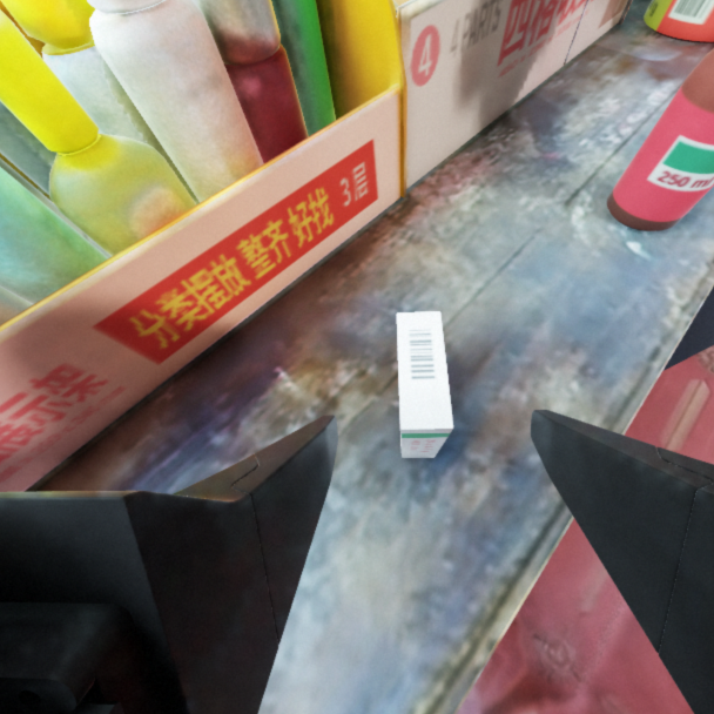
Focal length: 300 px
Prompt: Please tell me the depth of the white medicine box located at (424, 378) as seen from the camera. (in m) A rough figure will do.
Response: about 0.12 m

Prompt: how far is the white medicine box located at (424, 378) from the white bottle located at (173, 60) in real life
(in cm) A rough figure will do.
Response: about 18 cm

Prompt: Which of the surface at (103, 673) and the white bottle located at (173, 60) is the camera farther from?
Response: the white bottle located at (173, 60)

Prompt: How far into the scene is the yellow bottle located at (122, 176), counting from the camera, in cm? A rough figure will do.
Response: about 15 cm

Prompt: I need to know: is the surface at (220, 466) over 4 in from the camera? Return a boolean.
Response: true

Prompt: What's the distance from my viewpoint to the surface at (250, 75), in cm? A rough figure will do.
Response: about 17 cm

